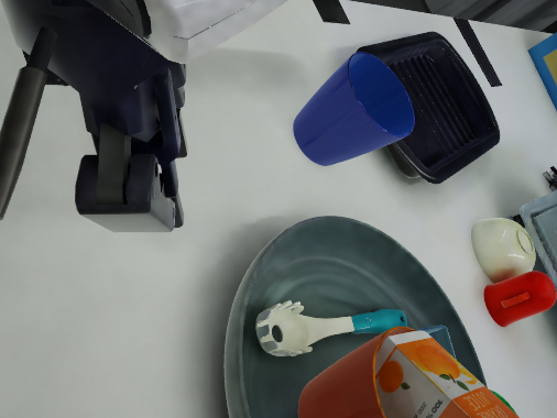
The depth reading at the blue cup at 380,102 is 56 cm.
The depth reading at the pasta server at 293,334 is 45 cm.
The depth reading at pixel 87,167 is 24 cm.
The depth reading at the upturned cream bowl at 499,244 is 67 cm.
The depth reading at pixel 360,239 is 52 cm.
